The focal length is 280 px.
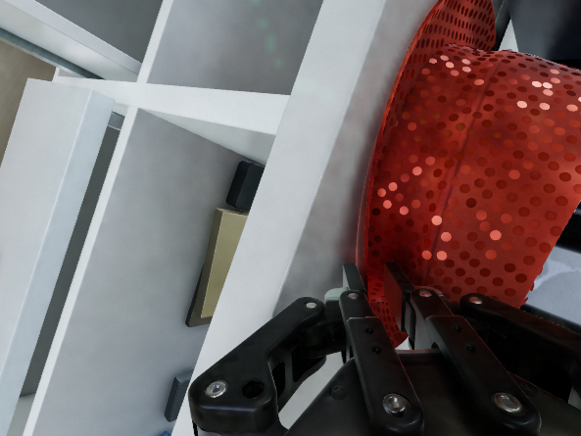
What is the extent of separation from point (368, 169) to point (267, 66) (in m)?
0.247

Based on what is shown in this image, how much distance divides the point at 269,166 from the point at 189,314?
0.273 m

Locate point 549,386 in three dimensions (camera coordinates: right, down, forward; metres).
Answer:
(0.088, 0.058, 0.088)

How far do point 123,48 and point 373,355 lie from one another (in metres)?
0.548

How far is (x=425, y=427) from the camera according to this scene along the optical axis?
0.062 metres

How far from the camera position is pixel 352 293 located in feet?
0.395

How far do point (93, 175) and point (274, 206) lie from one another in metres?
0.465

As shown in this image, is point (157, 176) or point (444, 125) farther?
point (157, 176)

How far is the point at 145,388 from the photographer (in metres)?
0.347

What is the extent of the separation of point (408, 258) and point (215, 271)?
0.238 m

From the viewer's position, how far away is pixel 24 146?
36.1 centimetres

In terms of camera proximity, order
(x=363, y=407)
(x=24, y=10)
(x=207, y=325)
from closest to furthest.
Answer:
(x=363, y=407)
(x=24, y=10)
(x=207, y=325)

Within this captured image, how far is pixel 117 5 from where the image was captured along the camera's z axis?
0.435m

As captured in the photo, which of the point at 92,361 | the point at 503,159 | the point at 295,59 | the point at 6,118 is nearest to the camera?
the point at 503,159

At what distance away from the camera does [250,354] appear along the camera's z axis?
0.089m

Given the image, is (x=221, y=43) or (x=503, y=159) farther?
(x=221, y=43)

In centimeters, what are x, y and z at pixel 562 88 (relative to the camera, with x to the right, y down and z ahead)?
(14.5, -6.9, 13.8)

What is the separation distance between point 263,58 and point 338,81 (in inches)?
9.22

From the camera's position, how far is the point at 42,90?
0.352 m

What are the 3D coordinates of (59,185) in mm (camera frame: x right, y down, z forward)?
(-189, -26, 256)

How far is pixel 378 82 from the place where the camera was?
13.2cm

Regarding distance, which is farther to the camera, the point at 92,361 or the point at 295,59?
the point at 295,59

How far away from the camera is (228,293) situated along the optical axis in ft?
0.482
